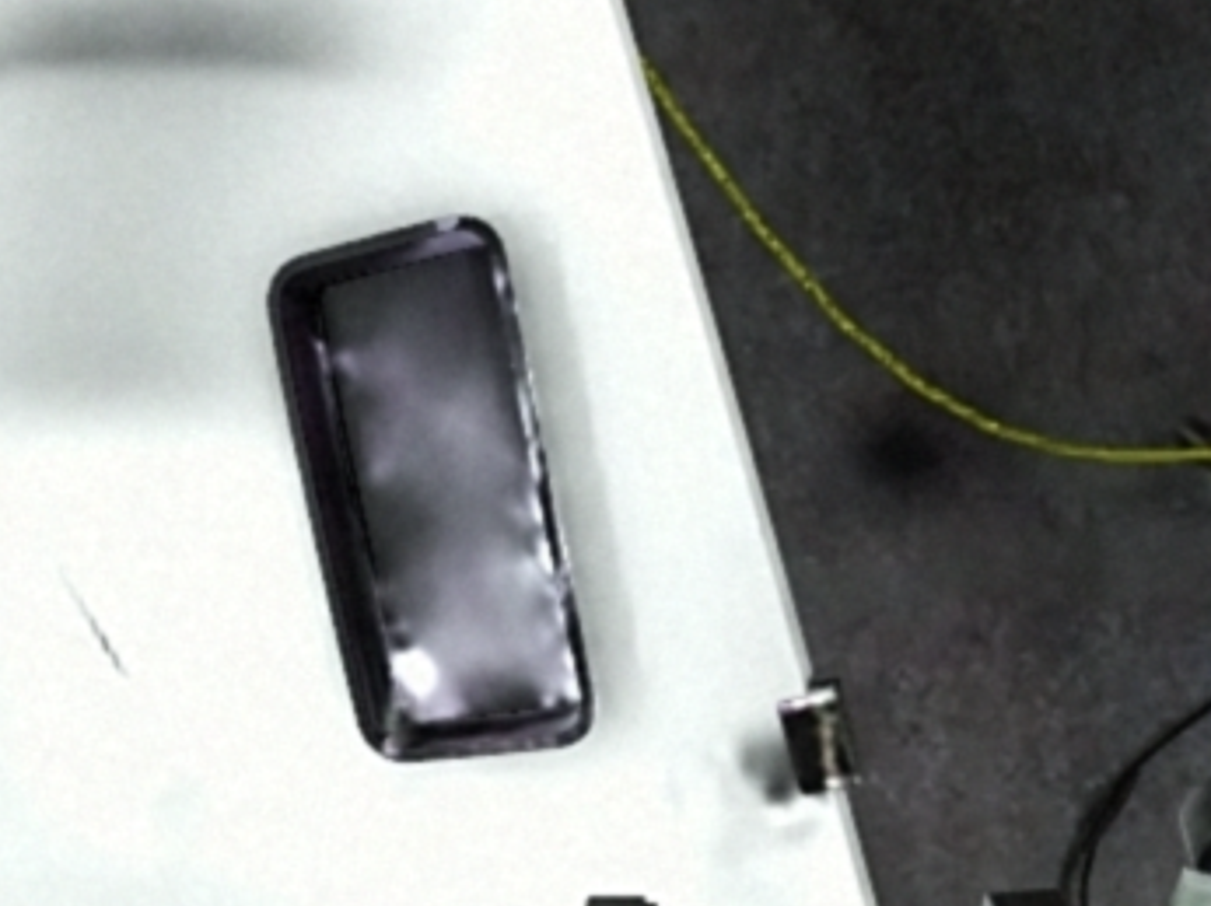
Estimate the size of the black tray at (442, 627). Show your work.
Physical span ~ 23.6 cm
Opposite edges: (376, 234), (482, 755)
Apparent span = sqrt((482 - 376)**2 + (755 - 234)**2) = 532 px
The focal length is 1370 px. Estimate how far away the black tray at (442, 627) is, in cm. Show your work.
Distance from the camera = focal length * physical span / apparent span = 1370 * 23.6 / 532 = 60.8 cm
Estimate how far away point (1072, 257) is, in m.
1.28
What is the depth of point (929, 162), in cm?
130.4
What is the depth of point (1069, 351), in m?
1.30
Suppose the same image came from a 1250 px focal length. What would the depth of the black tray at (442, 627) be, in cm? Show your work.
Distance from the camera = focal length * physical span / apparent span = 1250 * 23.6 / 532 = 55.5 cm
